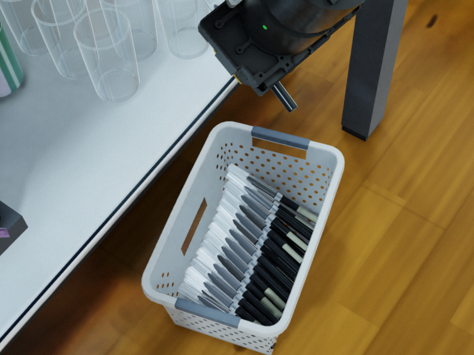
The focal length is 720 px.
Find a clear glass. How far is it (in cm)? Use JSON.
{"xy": [104, 64], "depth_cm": 81.5}
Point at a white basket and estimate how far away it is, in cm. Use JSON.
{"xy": [185, 209], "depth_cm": 83.9}
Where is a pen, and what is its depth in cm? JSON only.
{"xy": [224, 296], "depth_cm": 84.7}
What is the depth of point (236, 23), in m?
0.502
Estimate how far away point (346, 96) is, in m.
0.948
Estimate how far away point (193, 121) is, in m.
0.860
